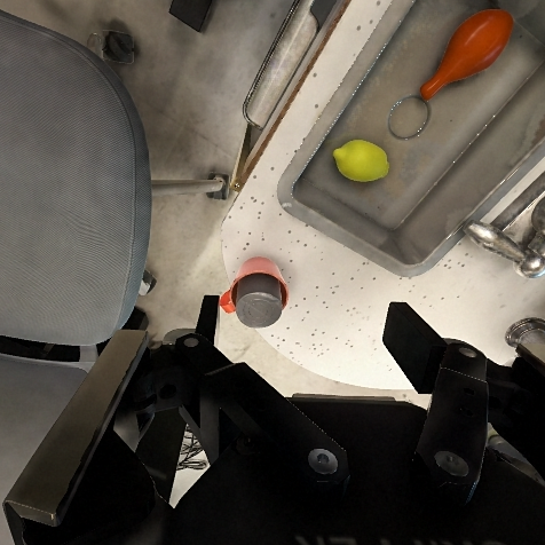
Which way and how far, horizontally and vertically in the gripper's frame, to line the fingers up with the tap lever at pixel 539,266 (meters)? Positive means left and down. (-0.225, 0.030)
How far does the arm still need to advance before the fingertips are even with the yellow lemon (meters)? 0.205
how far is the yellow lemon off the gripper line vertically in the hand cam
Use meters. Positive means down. -0.055
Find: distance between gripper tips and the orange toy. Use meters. 0.293
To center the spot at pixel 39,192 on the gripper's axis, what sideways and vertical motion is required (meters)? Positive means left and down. (0.290, -0.001)
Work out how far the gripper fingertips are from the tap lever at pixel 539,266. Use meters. 0.262
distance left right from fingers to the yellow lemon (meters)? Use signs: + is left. -0.086
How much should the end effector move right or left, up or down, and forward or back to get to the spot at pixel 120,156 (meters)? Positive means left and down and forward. (0.180, -0.046, 0.308)
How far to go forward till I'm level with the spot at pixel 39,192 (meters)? 0.305
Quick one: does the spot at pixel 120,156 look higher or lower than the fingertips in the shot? higher
